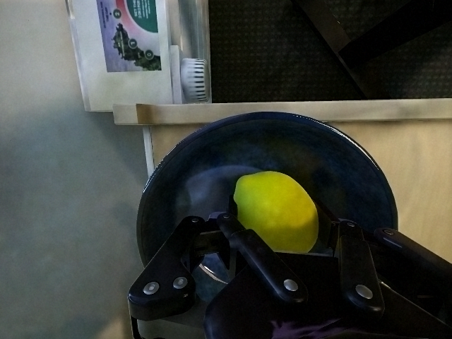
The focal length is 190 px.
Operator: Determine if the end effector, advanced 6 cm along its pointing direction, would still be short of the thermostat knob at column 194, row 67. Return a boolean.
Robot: True
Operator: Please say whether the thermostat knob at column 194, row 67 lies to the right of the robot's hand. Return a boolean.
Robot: False
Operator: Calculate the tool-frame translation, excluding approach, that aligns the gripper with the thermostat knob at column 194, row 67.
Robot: Left: 9.7 cm; up: 14.2 cm
